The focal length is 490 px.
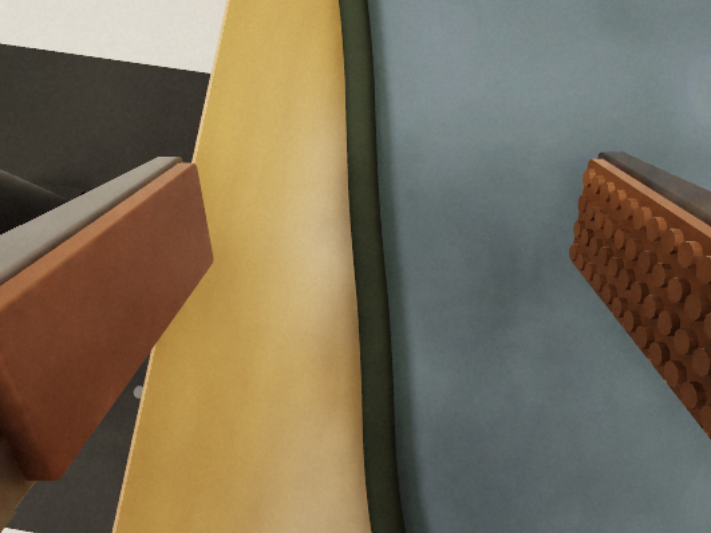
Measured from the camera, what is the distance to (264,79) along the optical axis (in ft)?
0.447

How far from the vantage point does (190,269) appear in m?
0.087

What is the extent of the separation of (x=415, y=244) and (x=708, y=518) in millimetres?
92

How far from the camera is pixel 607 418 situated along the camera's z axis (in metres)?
0.113

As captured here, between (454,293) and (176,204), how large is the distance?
0.222ft

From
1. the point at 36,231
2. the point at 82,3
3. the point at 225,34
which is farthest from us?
the point at 82,3

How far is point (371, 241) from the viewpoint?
118mm

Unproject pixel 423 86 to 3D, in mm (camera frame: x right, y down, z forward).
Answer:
(18, -47, 127)

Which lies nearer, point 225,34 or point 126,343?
point 126,343

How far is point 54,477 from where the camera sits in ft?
0.168

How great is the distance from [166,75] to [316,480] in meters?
0.528

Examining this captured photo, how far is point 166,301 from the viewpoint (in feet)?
0.254

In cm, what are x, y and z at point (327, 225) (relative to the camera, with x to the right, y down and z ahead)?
(-0.7, -1.1, 12.9)

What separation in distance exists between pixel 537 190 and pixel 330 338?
0.064 m

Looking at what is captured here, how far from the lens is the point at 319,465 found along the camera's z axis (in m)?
0.121

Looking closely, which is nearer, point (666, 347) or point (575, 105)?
point (666, 347)

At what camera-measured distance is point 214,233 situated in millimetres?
131

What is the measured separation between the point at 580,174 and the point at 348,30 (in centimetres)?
6.9

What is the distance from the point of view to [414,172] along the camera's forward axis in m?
0.124

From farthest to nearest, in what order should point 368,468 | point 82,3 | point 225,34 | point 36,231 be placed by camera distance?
point 82,3, point 225,34, point 368,468, point 36,231

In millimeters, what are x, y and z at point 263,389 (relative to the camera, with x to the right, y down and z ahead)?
(-23, 31, 124)

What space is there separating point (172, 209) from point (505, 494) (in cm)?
9.5

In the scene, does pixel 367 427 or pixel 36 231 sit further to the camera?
pixel 367 427
